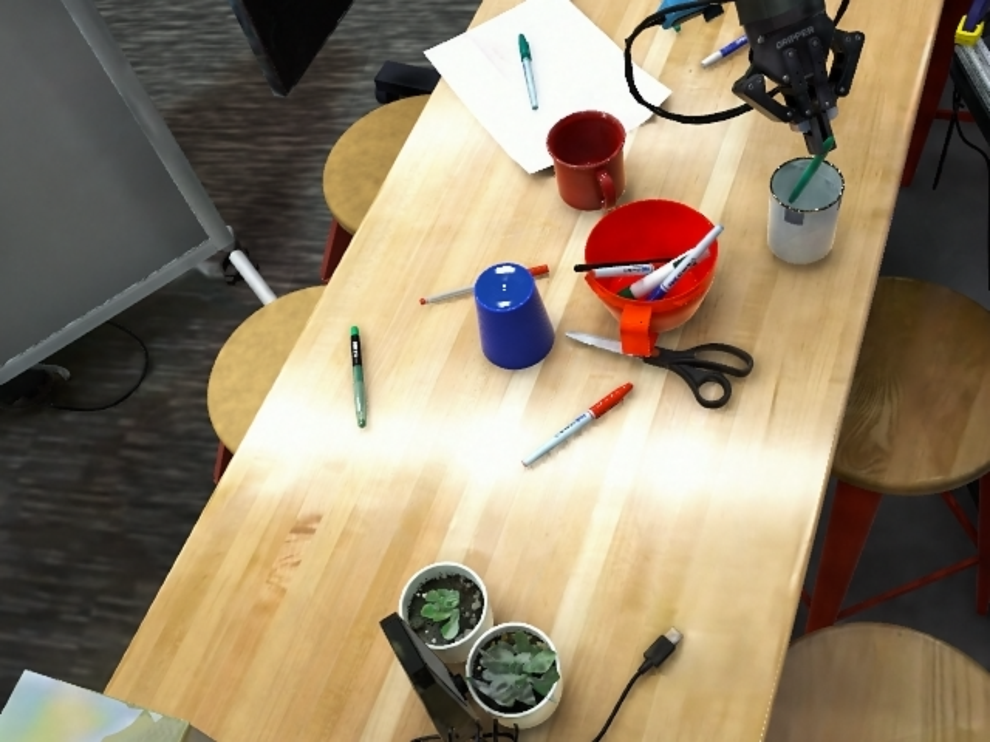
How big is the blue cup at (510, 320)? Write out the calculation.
Actual size ≈ 11.6 cm
Opposite edges: (489, 267), (529, 366)
Size in pixels = √((529 − 489)² + (366 − 267)²) = 107 px
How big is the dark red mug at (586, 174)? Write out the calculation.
Actual size ≈ 11.5 cm
Opposite edges: (586, 110), (586, 211)
Size in pixels = 211 − 110 = 101 px
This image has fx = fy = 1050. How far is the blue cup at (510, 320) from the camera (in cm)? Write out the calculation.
Depth = focal length × actual size ÷ size in pixels = 1050 × 11.6 ÷ 107 = 113.8 cm
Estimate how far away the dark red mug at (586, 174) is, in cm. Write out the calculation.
Depth = focal length × actual size ÷ size in pixels = 1050 × 11.5 ÷ 101 = 119.6 cm
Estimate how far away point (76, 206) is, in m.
2.03
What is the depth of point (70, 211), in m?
2.03
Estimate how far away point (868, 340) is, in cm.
143.2
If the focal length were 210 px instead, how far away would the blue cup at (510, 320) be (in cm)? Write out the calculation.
Depth = focal length × actual size ÷ size in pixels = 210 × 11.6 ÷ 107 = 22.8 cm
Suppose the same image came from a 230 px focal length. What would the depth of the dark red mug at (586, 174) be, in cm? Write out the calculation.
Depth = focal length × actual size ÷ size in pixels = 230 × 11.5 ÷ 101 = 26.2 cm
